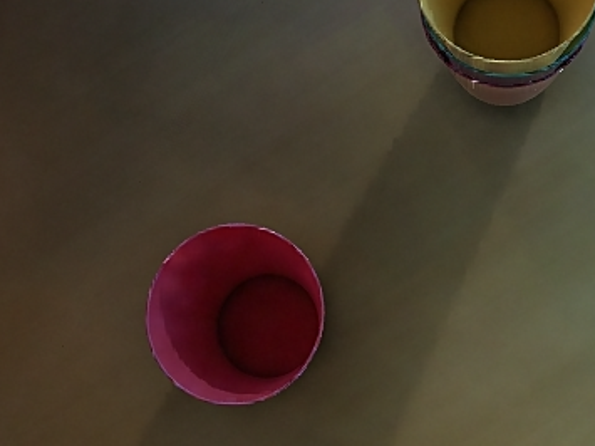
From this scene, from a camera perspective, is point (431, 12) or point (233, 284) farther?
point (233, 284)

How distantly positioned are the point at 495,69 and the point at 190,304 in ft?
0.586

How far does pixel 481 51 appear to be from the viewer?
566 millimetres

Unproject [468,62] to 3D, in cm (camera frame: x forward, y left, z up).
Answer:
(51.3, -7.3, 6.8)

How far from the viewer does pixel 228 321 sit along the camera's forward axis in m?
0.606

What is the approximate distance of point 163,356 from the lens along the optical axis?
531 millimetres

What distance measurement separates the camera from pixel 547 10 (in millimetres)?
564

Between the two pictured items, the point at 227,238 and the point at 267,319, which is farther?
the point at 267,319

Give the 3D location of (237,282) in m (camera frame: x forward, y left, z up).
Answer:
(0.604, 0.029, -0.029)

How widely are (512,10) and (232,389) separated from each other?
21.7 centimetres

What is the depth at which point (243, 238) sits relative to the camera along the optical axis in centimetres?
54.6

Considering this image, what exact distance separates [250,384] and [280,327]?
0.123 feet

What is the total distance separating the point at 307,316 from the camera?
0.600m

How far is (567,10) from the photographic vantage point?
0.544 metres

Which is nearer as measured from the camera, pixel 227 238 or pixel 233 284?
pixel 227 238

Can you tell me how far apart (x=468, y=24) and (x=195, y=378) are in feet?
0.671

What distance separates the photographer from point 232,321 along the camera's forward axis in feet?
1.986
